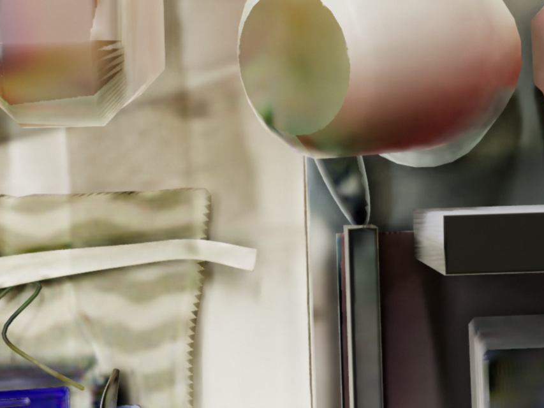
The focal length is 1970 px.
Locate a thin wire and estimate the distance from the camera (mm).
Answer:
(3, 335), 657 mm

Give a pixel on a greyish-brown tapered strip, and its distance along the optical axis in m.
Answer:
(106,401), 0.665 m

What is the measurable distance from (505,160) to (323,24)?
13.8 centimetres

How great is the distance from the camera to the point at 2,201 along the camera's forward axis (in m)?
0.675

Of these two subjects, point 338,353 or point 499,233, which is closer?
point 499,233

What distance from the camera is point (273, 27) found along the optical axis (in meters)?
0.512

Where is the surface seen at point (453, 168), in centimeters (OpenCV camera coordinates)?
(5.7, -1.1, 62.1)

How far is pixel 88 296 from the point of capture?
2.211 ft

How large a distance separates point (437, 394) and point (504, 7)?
12.3cm

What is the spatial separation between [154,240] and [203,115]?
0.047 m

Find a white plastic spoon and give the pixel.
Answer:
(8, 268)

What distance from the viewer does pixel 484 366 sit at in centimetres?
56.1

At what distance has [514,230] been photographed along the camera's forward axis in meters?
0.490

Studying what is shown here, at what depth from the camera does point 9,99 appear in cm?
48.8

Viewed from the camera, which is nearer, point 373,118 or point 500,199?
point 373,118

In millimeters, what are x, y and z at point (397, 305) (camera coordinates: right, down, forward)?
(39, 31, 611)

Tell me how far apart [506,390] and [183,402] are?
0.493 feet

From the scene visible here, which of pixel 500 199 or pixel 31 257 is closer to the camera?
pixel 500 199

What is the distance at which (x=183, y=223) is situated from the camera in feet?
2.209

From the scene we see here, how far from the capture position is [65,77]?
48.4cm
